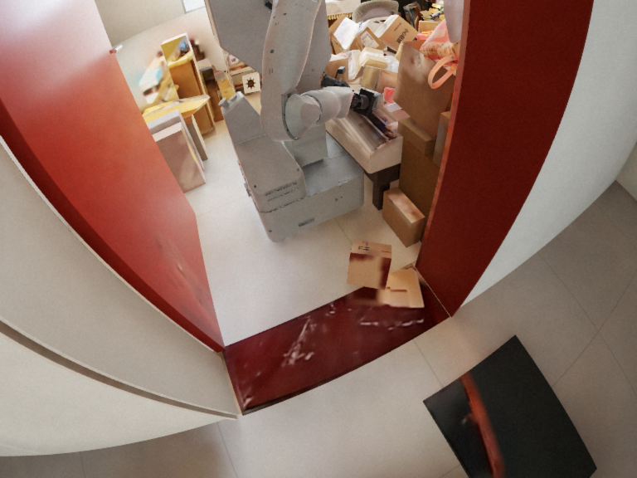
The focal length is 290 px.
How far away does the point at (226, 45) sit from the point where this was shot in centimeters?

75.2 cm.

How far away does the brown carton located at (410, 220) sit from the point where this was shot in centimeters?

113.4 cm.

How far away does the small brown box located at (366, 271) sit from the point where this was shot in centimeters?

105.3 cm.

